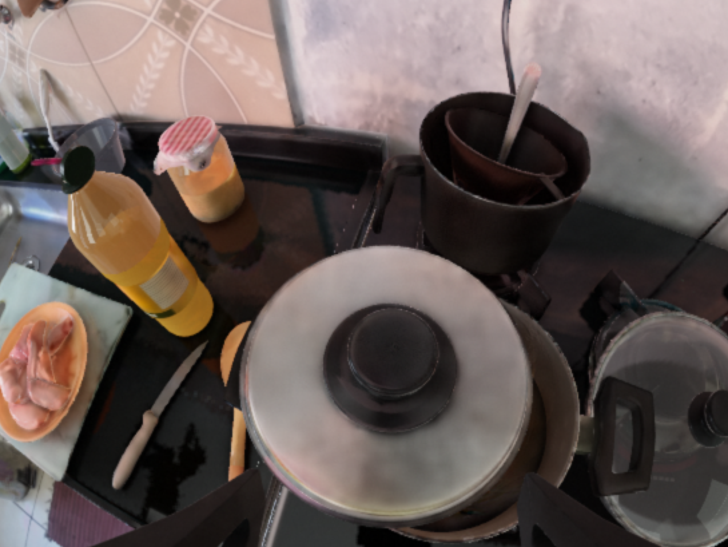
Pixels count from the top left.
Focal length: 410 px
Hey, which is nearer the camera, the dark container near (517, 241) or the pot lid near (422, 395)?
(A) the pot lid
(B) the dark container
A
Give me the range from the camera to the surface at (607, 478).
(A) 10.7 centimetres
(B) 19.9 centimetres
B
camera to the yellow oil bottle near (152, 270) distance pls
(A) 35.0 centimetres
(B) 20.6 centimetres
A
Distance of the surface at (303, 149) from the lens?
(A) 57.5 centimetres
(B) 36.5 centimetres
A
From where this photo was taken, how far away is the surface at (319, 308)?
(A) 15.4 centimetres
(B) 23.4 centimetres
B
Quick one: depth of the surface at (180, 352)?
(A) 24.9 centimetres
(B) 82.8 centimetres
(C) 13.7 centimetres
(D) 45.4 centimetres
D
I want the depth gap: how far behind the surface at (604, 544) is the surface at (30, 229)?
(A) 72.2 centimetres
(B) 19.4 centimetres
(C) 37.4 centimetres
A
